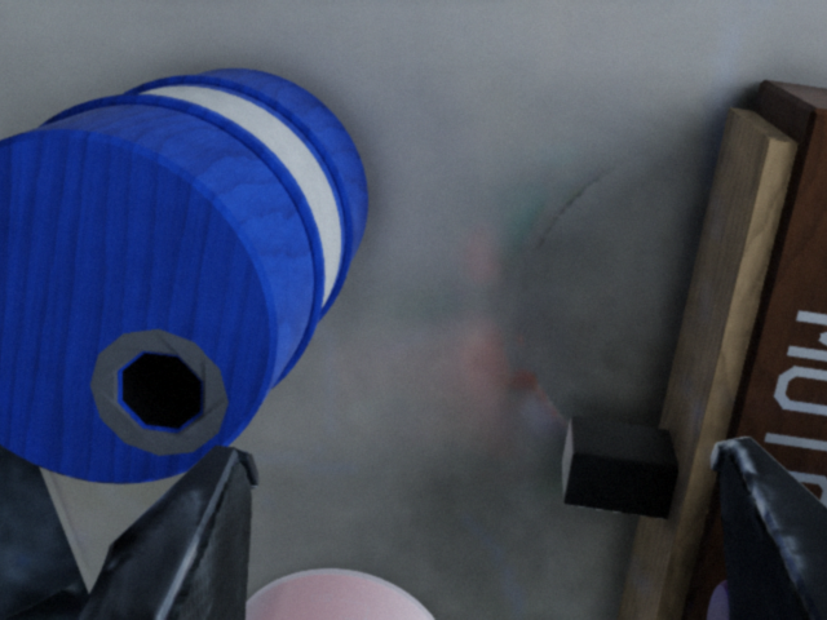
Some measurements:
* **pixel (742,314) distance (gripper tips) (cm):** 10.4
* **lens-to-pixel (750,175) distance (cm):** 19.3
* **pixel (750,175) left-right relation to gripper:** right
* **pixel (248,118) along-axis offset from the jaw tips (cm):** 9.3
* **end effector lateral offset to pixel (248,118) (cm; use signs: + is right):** -4.5
